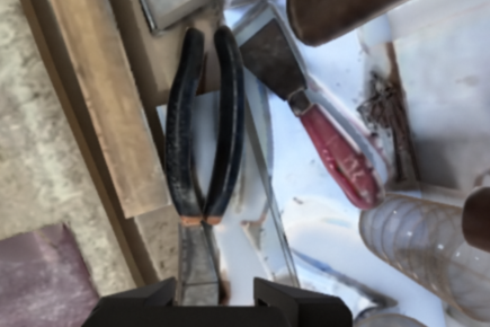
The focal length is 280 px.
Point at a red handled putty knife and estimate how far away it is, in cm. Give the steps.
Pixel: (286, 77)
Opposite edges: (255, 33), (369, 208)
Apparent span = sqrt((369 - 255)**2 + (208 - 33)**2) = 209 px
Actual span ~ 17.1 cm
Depth = focal length * actual span / apparent span = 280 * 17.1 / 209 = 22.9 cm
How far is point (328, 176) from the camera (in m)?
0.247
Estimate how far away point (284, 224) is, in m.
0.245
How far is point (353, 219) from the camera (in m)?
0.254
